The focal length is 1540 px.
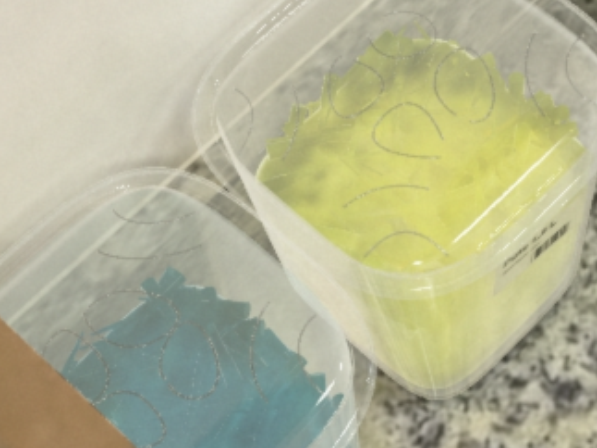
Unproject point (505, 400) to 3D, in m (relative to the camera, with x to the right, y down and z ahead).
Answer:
(0.087, 0.075, 0.652)

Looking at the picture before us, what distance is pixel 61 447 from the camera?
478mm

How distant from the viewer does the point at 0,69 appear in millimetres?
524

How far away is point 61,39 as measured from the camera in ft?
1.766

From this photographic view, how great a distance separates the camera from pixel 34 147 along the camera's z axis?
563 millimetres

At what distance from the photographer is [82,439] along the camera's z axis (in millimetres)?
476

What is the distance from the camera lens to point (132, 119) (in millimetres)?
598

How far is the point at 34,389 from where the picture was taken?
19.16 inches

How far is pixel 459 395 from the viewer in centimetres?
65.6

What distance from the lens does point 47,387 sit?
0.485 m
